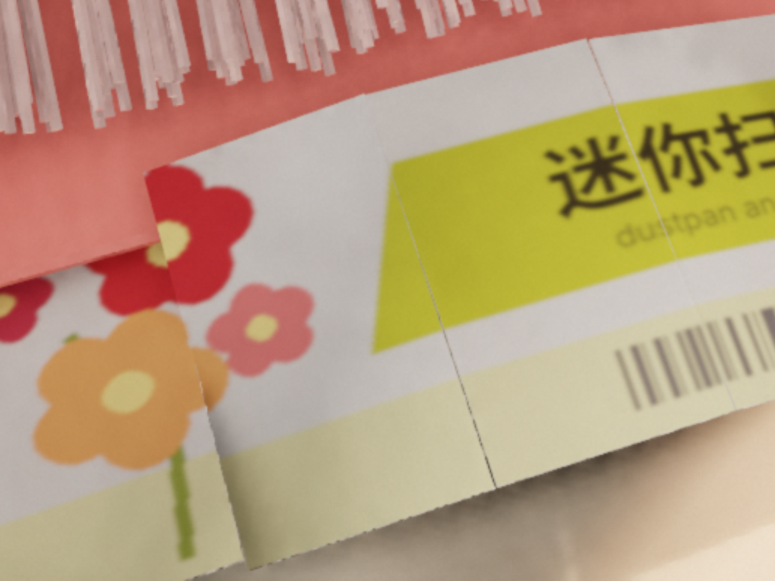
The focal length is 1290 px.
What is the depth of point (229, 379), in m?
0.123
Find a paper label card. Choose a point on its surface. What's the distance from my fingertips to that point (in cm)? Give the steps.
Where the fingertips would meet: at (499, 453), depth ≈ 8.2 cm
Paper label card: at (699, 307), depth ≈ 12.4 cm
Ahead = object depth − fingertip depth = 12.4 − 8.2 = 4.2 cm
Right of the fingertips ≈ 2.1 cm
Down from the fingertips ≈ -0.4 cm
Straight-line distance = √(ahead² + right² + down²) = √(4.2² + 2.1² + (-0.4)²) = 4.7 cm
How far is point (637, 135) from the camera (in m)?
0.130
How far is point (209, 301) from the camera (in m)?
0.125
